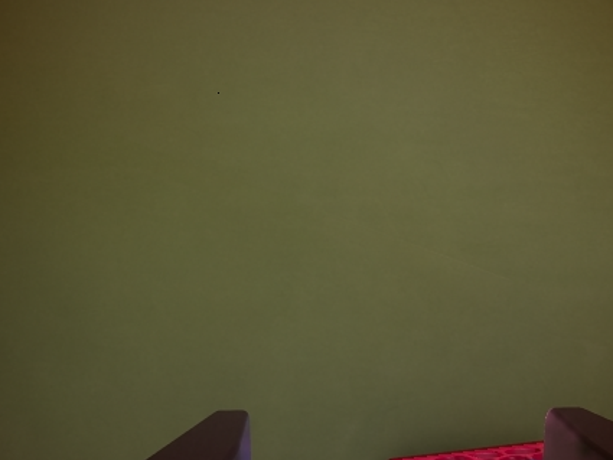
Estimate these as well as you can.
Check: the spot at pixel (168, 253) nearer than 20 inches to camera? (yes/no)
Yes.

Compute the norm of the vector from the spot at pixel (168, 253) to the spot at pixel (329, 330). I need it in inches.
About 2.9 inches.

Depth estimate for the spot at pixel (496, 16), please. I need it in inches.
About 15.4 inches.

camera to the spot at pixel (329, 330) distance pls
I need it in inches.
About 13.5 inches.

